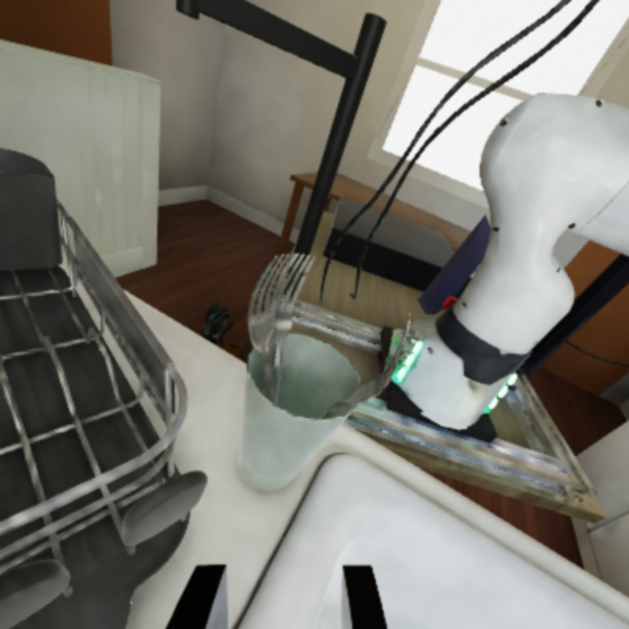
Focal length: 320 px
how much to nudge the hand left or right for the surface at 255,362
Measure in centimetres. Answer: Roughly 3.5 centimeters left.
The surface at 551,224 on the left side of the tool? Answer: No
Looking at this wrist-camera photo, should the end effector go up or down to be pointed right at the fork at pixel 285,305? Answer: In the picture, up.
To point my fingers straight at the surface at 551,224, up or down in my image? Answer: It's up.
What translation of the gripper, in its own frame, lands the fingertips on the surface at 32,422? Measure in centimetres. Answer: The gripper should go 21.2 centimeters left, 1.7 centimeters down and 17.9 centimeters forward.
